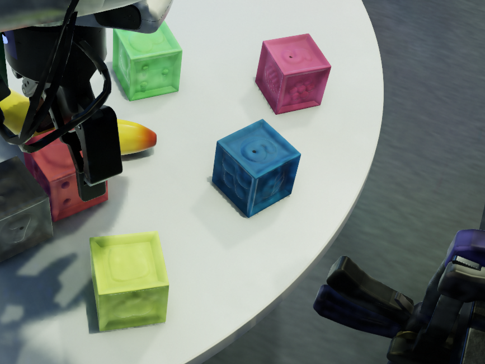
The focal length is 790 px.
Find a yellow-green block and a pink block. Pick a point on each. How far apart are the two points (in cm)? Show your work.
Yellow-green block: pixel (132, 266), depth ≈ 60.8 cm
Pink block: pixel (300, 78), depth ≈ 79.1 cm
Gap across the image ≈ 22.6 cm
Depth gap = 79.1 − 60.8 = 18.3 cm
Straight-line distance = √(gap across the image² + depth gap²) = √(22.6² + 18.3²) = 29.1 cm
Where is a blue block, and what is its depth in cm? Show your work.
Location: (265, 169)
Opposite edges: (225, 195), (283, 137)
Apparent size = √((283 − 225)² + (195 − 137)²) = 82 px
True size ≈ 7.5 cm
Distance from the camera = focal length × true size ÷ apparent size = 790 × 7.5 ÷ 82 = 72.3 cm
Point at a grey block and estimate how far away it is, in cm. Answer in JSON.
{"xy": [2, 187], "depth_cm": 63.8}
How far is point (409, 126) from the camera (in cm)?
194.1
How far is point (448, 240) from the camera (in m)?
1.720
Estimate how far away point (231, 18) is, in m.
0.906
